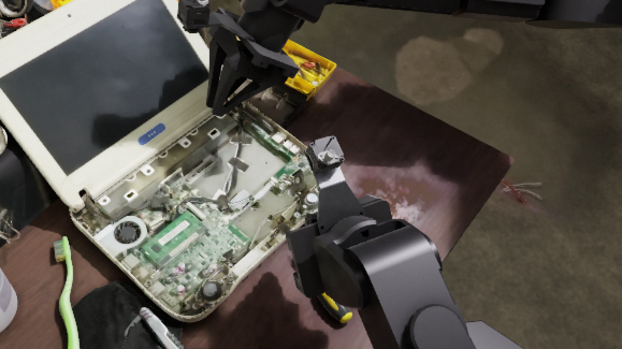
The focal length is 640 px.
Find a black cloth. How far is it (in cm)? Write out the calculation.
Location: (107, 307)
Endpoints: (79, 345), (181, 327)
Apparent size = √((181 − 79)² + (345 − 327)²) = 104 px
Real size ≈ 10.4 cm
Depth = focal length × real size ÷ apparent size = 640 × 10.4 ÷ 104 = 64.0 cm
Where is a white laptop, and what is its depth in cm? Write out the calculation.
Location: (105, 93)
Endpoints: (44, 15), (258, 265)
Apparent size = √((258 − 44)² + (265 − 15)²) = 329 px
Real size ≈ 37.0 cm
Depth = focal length × real size ÷ apparent size = 640 × 37.0 ÷ 329 = 72.0 cm
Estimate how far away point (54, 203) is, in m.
0.771
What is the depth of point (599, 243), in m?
1.650
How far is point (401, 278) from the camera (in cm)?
48.9
